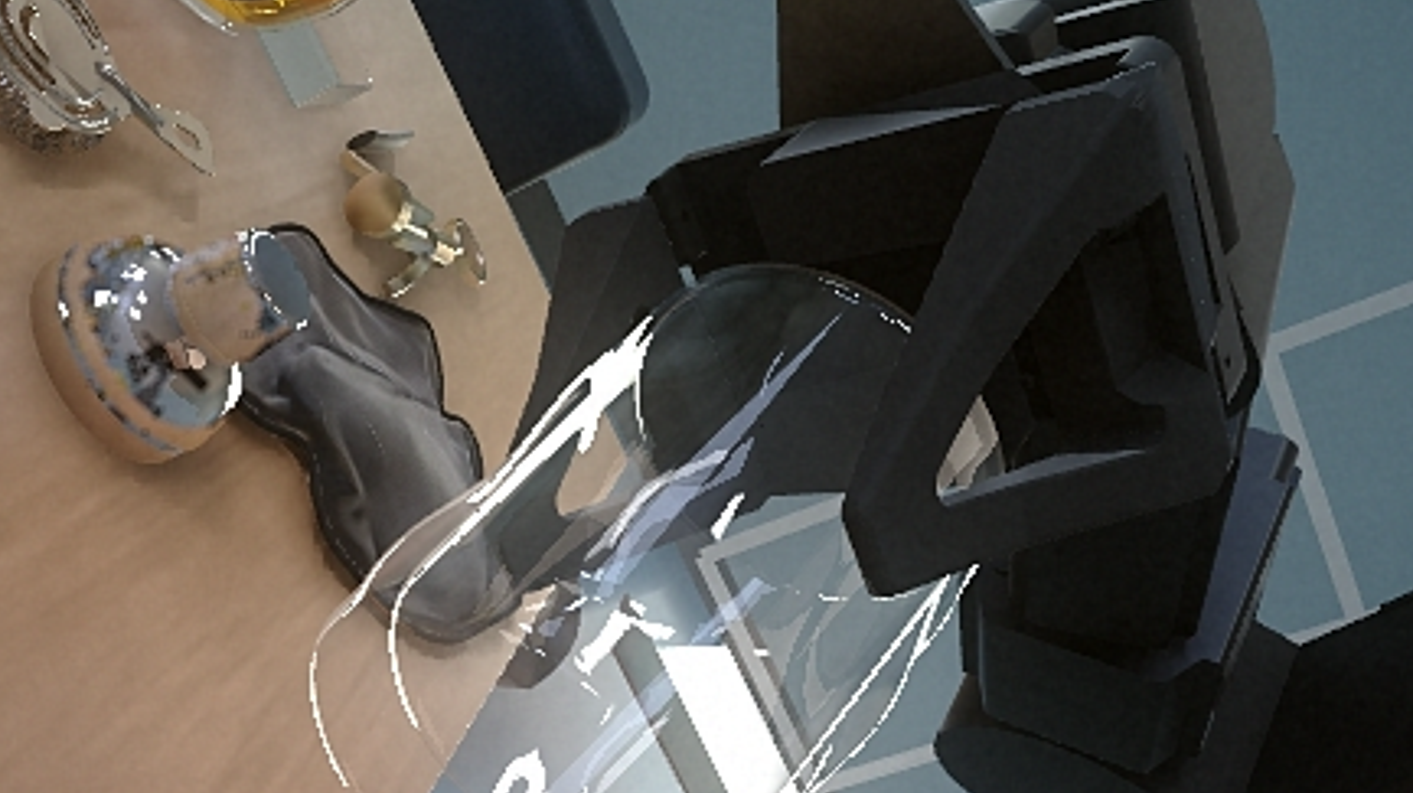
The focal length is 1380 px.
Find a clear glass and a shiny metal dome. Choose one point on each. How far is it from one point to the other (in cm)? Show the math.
Clear glass: at (693, 644), depth ≈ 16.0 cm
Shiny metal dome: at (135, 311), depth ≈ 49.2 cm
Difference in the image plane ≈ 18.9 cm
Depth difference = 49.2 - 16.0 = 33.2 cm
Distance = √(difference in the image plane² + depth difference²) = √(18.9² + 33.2²) = 38.2 cm
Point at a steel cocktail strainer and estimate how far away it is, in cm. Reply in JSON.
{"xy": [76, 57], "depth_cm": 54.3}
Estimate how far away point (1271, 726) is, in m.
0.513
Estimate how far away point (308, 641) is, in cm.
59.0
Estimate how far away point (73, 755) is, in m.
0.440
